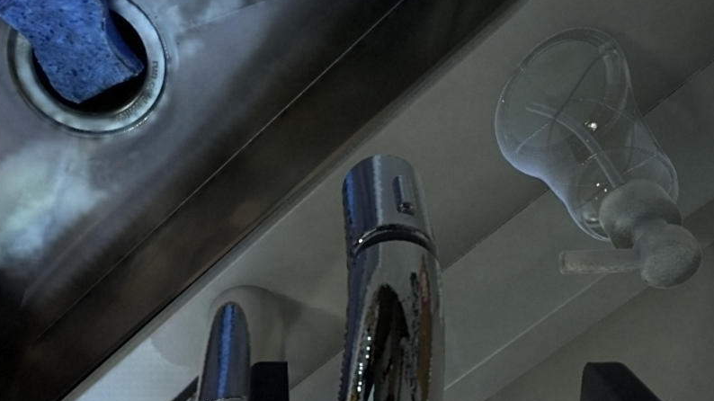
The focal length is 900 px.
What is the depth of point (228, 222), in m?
0.621
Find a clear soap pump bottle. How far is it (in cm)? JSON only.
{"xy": [550, 115], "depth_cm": 45.9}
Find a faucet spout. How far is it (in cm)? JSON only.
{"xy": [378, 378], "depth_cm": 22.8}
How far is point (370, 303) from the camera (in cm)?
24.4
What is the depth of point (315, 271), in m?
0.586
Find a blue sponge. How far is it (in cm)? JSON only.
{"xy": [50, 18], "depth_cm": 65.3}
